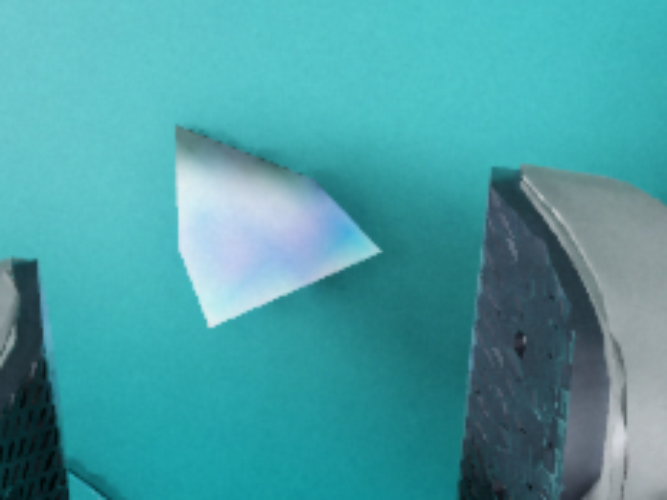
* **the white angular scrap located at (297,237) distance from lens:** 167 mm
* **viewer distance to pixel (516,61):** 161 mm
* **point-to-point distance the white angular scrap located at (297,237)–pixel (516,61):** 36 mm
* **pixel (116,214) depth from viewpoint:** 166 mm
* **pixel (418,214) to pixel (116,214) dist:** 40 mm
